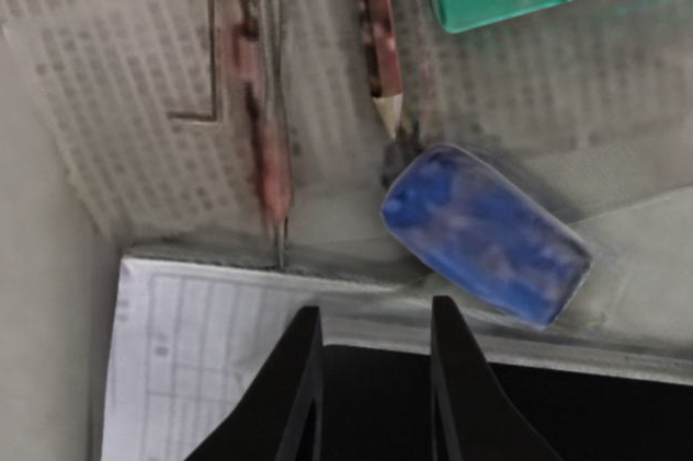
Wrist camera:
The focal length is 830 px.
The small blue eraser at (495,222) sideways from the fingers: how far, in cm?
2.5 cm right, roughly.
Determine the left-right offset of the point at (467,228) from the fingertips. (Unit: cm)
Roughly 1.9 cm right for the point at (467,228).
How much lateral travel brings the tool tip in line with the point at (399,433), in cm?
For the point at (399,433): 0.4 cm right.
